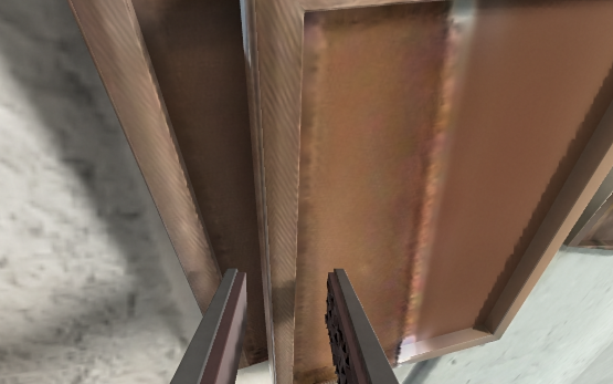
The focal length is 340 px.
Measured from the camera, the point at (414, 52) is 8.9 centimeters away.
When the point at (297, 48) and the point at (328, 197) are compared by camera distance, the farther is the point at (328, 197).
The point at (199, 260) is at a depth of 12.0 centimeters.
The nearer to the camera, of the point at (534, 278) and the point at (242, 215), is the point at (242, 215).
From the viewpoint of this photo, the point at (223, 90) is 9.4 centimeters away.
